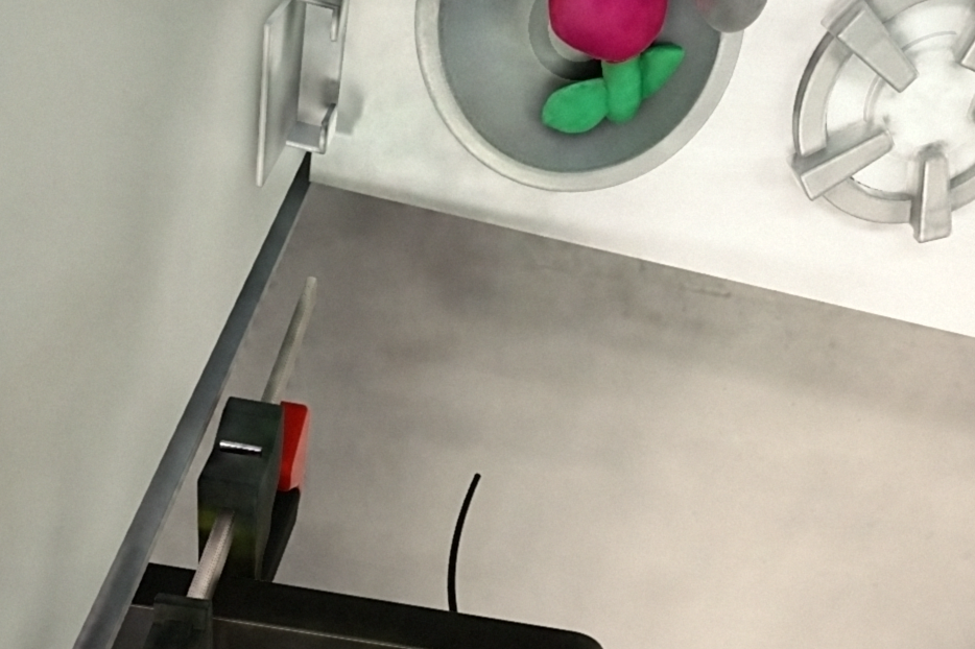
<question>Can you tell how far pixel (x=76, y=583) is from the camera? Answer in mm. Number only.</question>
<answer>224</answer>
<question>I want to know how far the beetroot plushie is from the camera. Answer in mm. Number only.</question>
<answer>406</answer>
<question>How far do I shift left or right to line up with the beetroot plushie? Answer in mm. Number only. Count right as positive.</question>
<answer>42</answer>
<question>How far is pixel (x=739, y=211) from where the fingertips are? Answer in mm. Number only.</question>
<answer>443</answer>
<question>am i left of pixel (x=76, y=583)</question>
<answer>No</answer>
